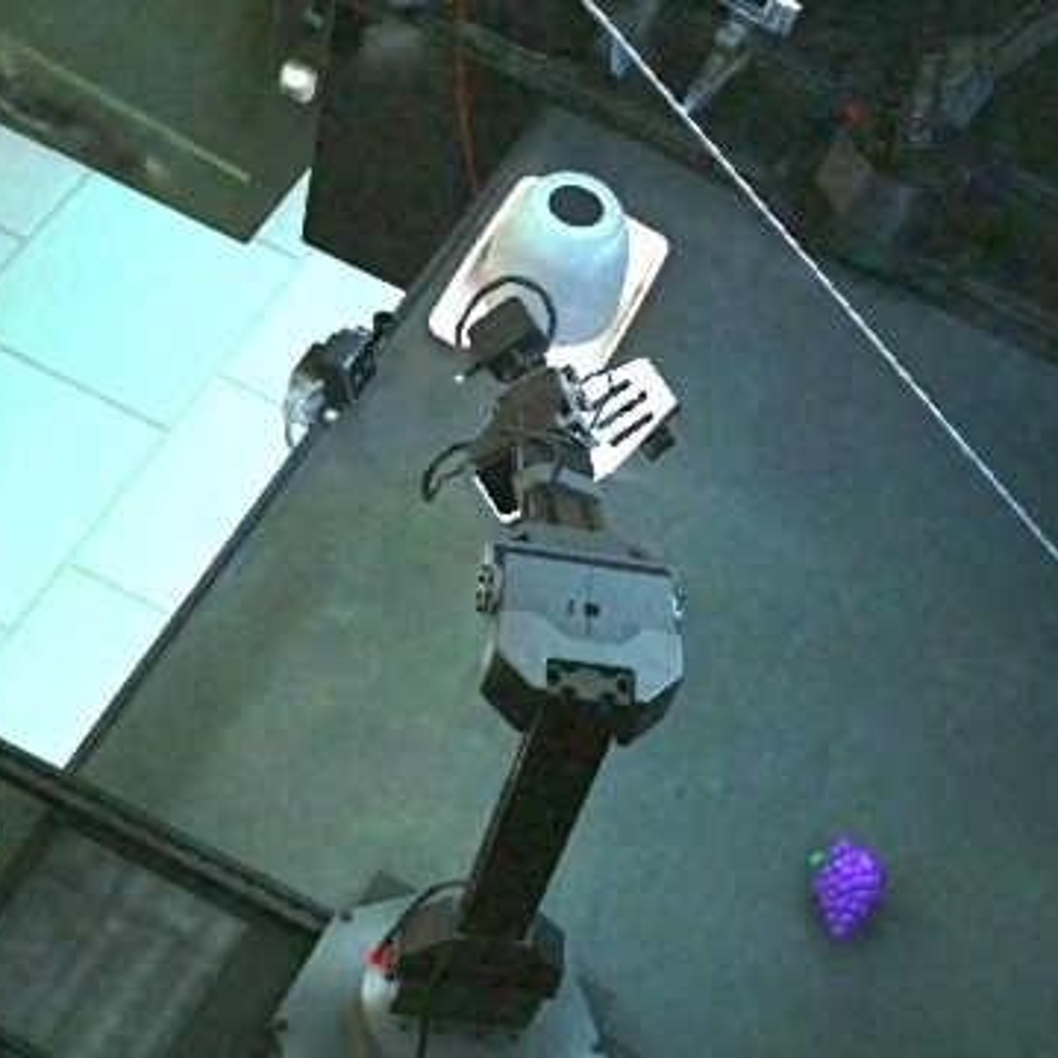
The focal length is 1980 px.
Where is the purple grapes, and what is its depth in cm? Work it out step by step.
Position in the image: (844, 903)
Opposite edges: (814, 855), (866, 907)
Apparent size = √((866 - 814)² + (907 - 855)²) = 74 px
Real size ≈ 5.2 cm
Depth = focal length · real size / apparent size = 1980 · 5.2 / 74 = 139.1 cm
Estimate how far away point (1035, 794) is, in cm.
155.1
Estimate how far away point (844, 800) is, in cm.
150.8
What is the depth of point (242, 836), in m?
1.381
